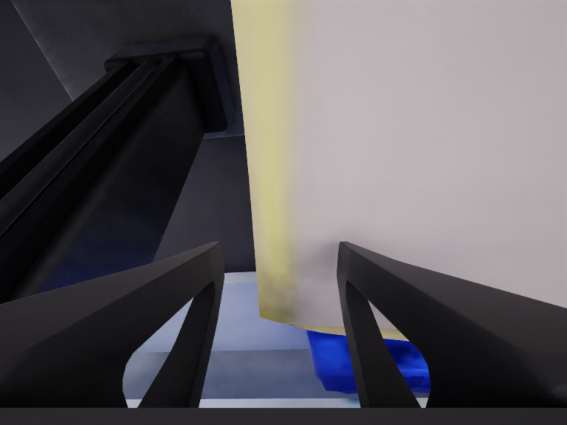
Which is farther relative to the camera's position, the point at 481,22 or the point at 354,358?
the point at 354,358

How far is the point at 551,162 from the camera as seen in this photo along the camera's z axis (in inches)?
3.25

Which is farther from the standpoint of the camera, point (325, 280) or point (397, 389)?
point (325, 280)

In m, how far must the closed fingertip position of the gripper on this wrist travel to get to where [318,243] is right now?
0.015

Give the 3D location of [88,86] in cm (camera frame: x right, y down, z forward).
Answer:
(-34.9, -22.5, 53.7)

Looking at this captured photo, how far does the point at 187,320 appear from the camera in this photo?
0.085 metres

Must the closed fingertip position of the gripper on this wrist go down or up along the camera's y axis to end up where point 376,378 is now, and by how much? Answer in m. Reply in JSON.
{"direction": "down", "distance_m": 0.026}

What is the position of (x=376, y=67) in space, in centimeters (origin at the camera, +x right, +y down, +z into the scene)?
(2.1, -3.3, 6.9)

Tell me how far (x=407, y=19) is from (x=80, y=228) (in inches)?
8.81

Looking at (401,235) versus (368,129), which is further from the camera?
(401,235)

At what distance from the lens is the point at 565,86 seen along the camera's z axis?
70 millimetres

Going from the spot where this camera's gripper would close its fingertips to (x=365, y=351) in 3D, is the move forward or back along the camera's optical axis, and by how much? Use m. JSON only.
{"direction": "back", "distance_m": 0.026}

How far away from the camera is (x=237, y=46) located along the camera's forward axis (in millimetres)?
71

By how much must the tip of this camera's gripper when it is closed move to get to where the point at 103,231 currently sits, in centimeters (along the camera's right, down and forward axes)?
(-13.6, -0.2, 12.3)

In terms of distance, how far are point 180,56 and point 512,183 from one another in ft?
1.470

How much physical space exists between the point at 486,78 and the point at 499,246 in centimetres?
6.2

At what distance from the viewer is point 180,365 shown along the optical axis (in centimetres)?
7.7

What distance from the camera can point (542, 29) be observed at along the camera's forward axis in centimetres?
6.3

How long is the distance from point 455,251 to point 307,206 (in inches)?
2.23

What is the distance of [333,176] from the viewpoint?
8.9 cm

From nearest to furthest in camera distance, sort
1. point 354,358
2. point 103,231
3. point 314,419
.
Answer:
1. point 314,419
2. point 354,358
3. point 103,231

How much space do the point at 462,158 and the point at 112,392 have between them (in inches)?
3.66

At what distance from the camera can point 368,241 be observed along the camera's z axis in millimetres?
106

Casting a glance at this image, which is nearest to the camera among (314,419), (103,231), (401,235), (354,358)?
(314,419)

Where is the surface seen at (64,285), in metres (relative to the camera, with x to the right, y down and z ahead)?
(-0.138, 0.046, 0.189)

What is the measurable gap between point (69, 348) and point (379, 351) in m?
0.071

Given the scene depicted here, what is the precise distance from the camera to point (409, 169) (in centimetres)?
8.6
